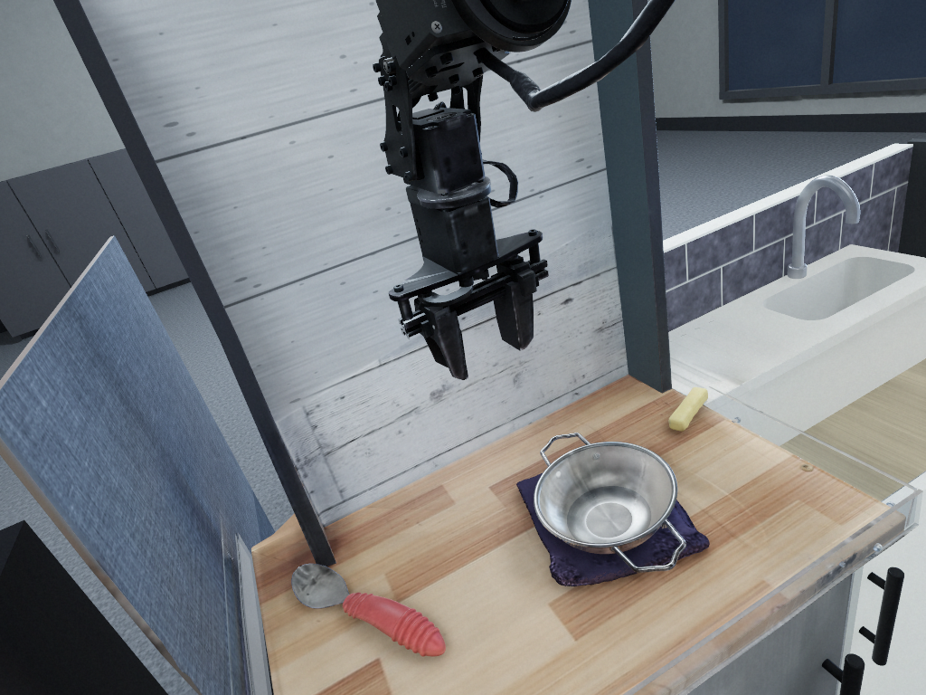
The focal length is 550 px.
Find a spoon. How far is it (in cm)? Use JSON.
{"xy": [390, 621], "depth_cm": 35.1}
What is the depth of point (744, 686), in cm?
38.3
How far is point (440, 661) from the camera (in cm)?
33.7
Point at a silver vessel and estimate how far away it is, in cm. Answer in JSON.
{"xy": [590, 491], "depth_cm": 41.5}
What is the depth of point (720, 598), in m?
0.33
